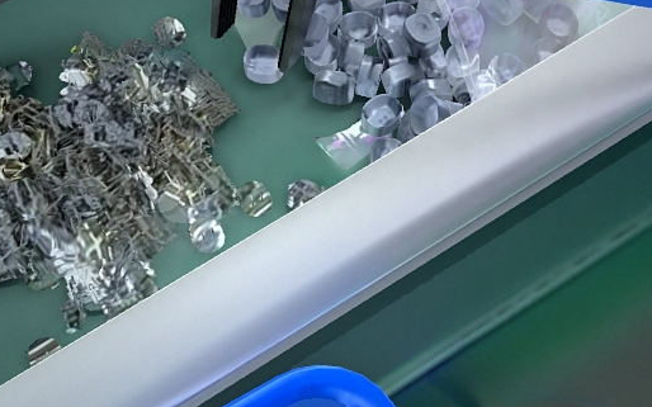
Operator: dist the spot at pixel (336,384) to the spot at pixel (133,138), in centimetres?
Robot: 39.3
Operator: Is the spot at pixel (336,384) nearer the camera than the spot at pixel (138,74) is?
Robot: yes
Operator: Please report the distance between the lens and the spot at pixel (9,240). Give it in centimetres.
Robot: 62.1
Operator: Distance of the spot at pixel (393,38) from the lens, in centimetres?
Robot: 68.1
Operator: How far away does the spot at pixel (1,147) sit from the point where this was shot, in centimetres?
Robot: 64.4
Operator: Is the spot at pixel (217,180) less than 200 cm from the camera?
Robot: yes
Operator: Is the spot at pixel (133,138) out past 100 cm from the camera?
Robot: no
